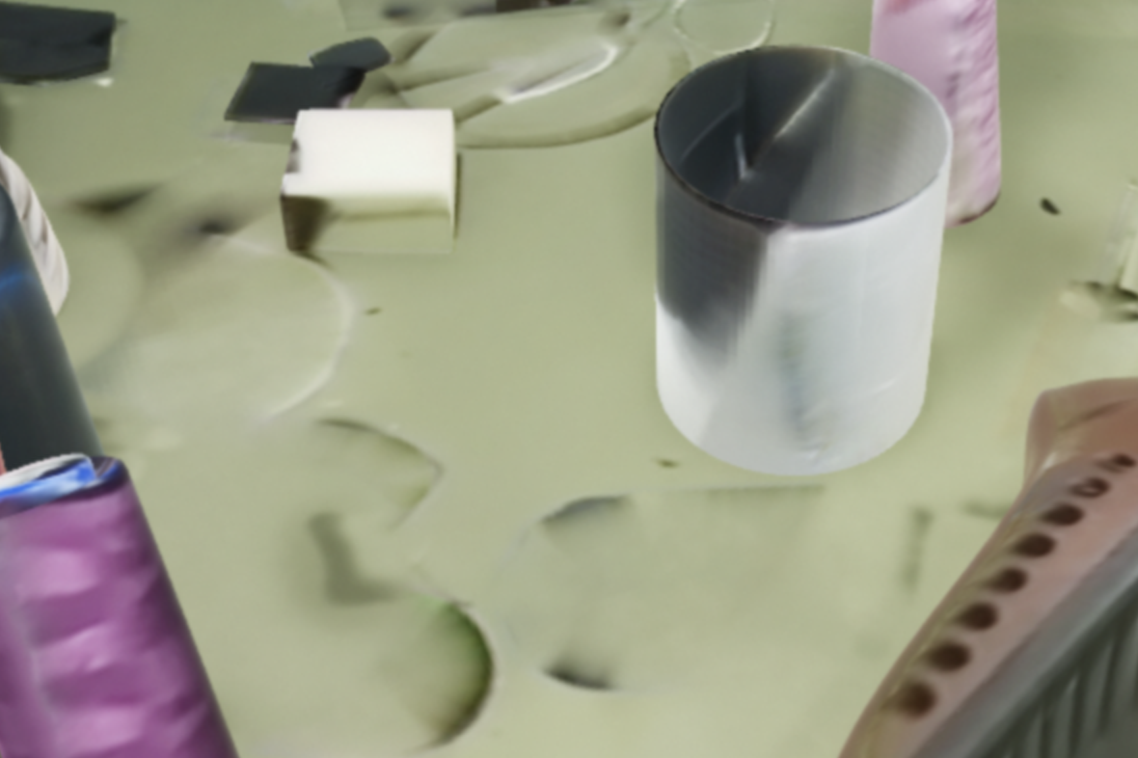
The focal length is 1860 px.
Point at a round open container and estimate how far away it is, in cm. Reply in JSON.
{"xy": [806, 229], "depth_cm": 49.5}
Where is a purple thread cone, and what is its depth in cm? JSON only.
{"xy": [98, 644], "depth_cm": 39.7}
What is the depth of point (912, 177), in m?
0.57
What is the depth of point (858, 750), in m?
0.41
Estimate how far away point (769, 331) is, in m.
0.52
